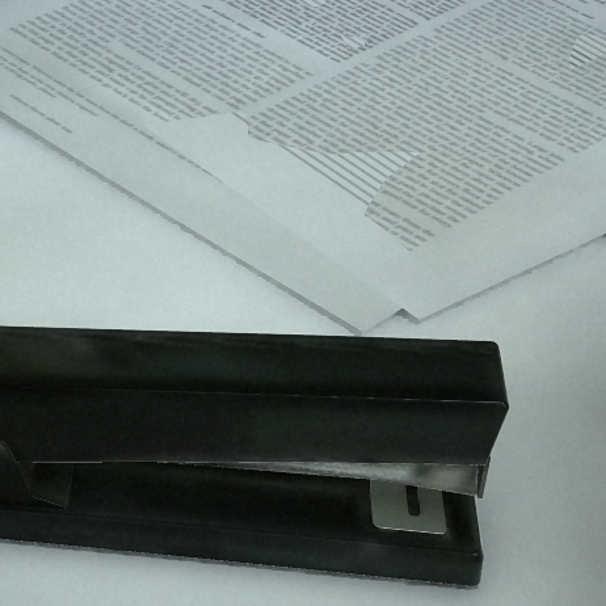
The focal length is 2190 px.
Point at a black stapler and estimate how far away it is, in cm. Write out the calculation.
Pixel: (333, 496)
Opposite edges: (150, 553), (172, 330)
Span in the image = sqrt((172 - 150)^2 + (553 - 330)^2) = 224 px
Actual span ≈ 5.6 cm
Depth = focal length * actual span / span in the image = 2190 * 5.6 / 224 = 54.8 cm
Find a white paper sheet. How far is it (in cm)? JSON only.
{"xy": [509, 53], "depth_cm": 79.0}
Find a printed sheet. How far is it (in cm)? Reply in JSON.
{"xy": [319, 215], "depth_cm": 68.7}
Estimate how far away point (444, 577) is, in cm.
55.1
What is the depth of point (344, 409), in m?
0.530
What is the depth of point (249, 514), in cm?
55.2
